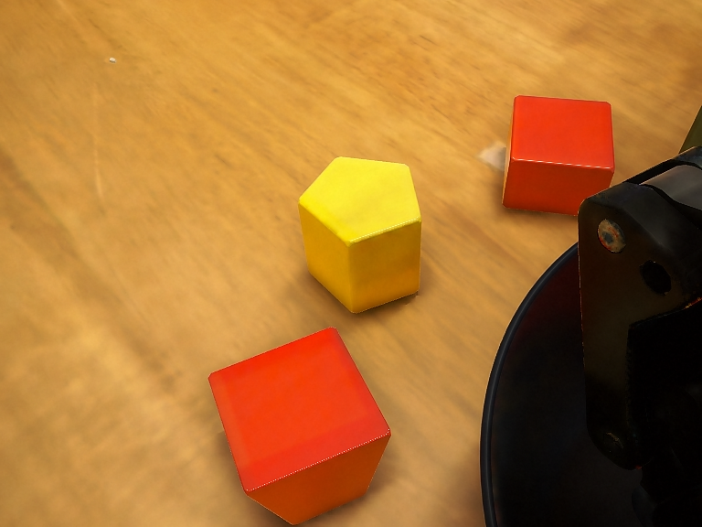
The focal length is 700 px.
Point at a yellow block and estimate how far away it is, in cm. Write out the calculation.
Position in the image: (362, 251)
Edge pixels: (350, 158), (374, 306)
Apparent size = sqrt((374 - 350)^2 + (306 - 158)^2) = 150 px
Actual size: about 5.2 cm
Distance from the camera = focal length * actual size / apparent size = 700 * 5.2 / 150 = 24.3 cm
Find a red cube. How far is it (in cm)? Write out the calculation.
Position in the image: (573, 145)
Edge pixels: (556, 212), (564, 98)
Apparent size = sqrt((564 - 556)^2 + (212 - 98)^2) = 114 px
Actual size: about 4.5 cm
Distance from the camera = focal length * actual size / apparent size = 700 * 4.5 / 114 = 27.6 cm
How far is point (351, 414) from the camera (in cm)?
19.1
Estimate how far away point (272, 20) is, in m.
0.36
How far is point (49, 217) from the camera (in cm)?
28.2
